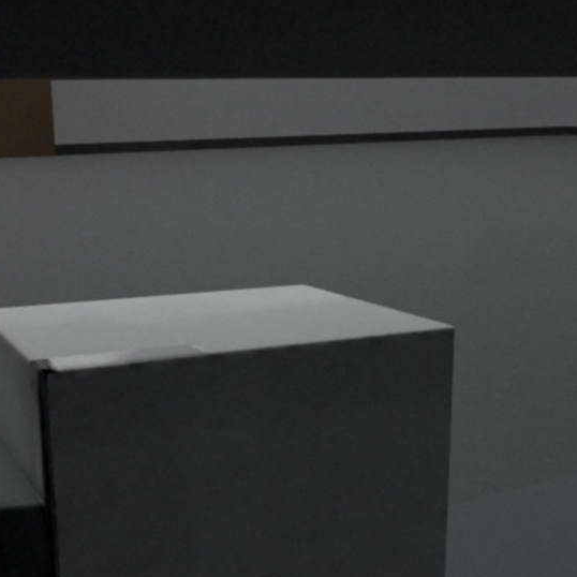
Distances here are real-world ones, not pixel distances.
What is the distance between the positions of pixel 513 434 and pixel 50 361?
1.41 m

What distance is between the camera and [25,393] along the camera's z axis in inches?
20.93

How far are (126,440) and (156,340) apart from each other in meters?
0.06

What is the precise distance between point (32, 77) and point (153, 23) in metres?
0.05

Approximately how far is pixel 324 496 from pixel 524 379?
1.62 metres

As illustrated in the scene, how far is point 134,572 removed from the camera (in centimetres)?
53.9

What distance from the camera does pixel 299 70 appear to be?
1.351 ft

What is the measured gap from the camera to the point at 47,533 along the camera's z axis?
20.65 inches

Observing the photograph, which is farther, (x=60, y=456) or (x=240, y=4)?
(x=60, y=456)

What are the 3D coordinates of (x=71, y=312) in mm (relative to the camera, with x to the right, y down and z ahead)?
(-142, 16, 617)

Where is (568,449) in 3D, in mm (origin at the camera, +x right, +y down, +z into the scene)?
(512, 295, 1712)

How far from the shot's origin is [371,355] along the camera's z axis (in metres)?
0.56

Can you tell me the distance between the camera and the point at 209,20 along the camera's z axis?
0.39 metres

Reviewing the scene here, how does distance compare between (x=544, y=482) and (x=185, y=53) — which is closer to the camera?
(x=185, y=53)

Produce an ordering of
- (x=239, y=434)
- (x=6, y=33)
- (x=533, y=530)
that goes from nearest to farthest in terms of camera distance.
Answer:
(x=6, y=33)
(x=239, y=434)
(x=533, y=530)

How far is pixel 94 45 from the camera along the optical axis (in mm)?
374

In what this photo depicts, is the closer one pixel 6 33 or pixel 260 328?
pixel 6 33

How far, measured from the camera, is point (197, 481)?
1.774 ft

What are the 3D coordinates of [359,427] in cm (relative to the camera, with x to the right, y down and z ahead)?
(4.3, 8.4, 56.9)

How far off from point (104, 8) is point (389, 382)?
0.29m

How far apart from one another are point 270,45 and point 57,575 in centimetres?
31.4

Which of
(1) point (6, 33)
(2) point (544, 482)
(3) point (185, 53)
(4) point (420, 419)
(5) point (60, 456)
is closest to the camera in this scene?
(1) point (6, 33)

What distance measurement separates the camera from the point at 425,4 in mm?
430
